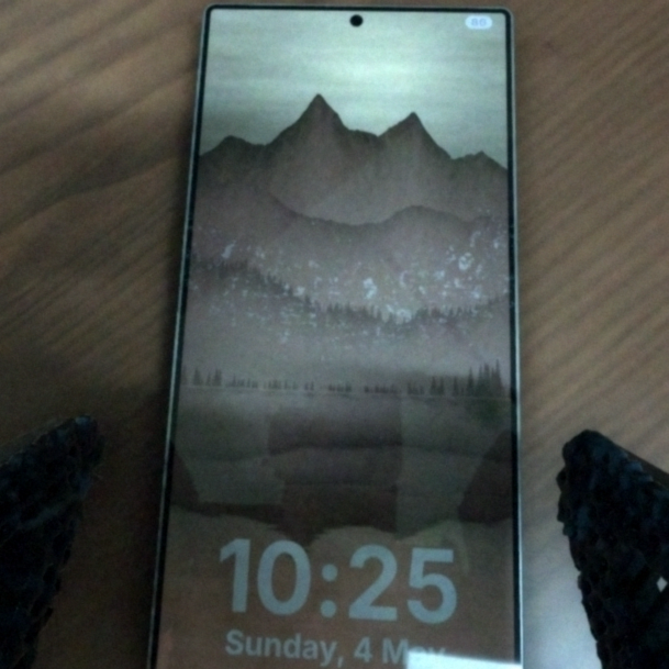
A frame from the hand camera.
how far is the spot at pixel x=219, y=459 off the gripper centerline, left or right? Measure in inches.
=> Left: 1 in
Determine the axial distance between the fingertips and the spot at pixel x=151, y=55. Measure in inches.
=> 4 in
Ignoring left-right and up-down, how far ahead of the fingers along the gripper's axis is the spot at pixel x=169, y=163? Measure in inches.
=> 3 in
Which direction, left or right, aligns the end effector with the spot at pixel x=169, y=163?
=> Left
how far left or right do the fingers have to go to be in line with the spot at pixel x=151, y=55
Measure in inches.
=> Left: 2 in
